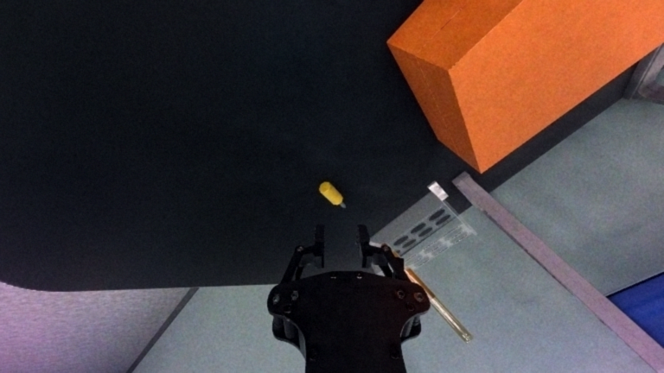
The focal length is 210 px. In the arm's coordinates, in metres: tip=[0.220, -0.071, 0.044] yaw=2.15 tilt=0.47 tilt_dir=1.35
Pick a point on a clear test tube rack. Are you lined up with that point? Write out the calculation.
Clear test tube rack: at (436, 205)
Where the gripper would land: (315, 177)
Error right in the picture ≈ 0.207 m
Error up in the picture ≈ -0.118 m
Picture right, in the arm's axes = (cos(yaw), sin(yaw)) = (cos(2.15), sin(2.15)) = (-0.547, 0.837)
Picture up, in the arm's axes = (-sin(yaw), cos(yaw)) = (-0.837, -0.547)
Move = error right × picture right + error up × picture up = 0.207 × (-0.547, 0.837) + (-0.118) × (-0.837, -0.547) = (-0.014, 0.238) m
Goal = tip + move = (0.220, -0.071) + (-0.014, 0.238) = (0.206, 0.167) m
Length of the move = √((-0.014)² + 0.238²) = 0.238 m
Lined up (within 0.02 m)? 0.238 ≥ 0.02, so no
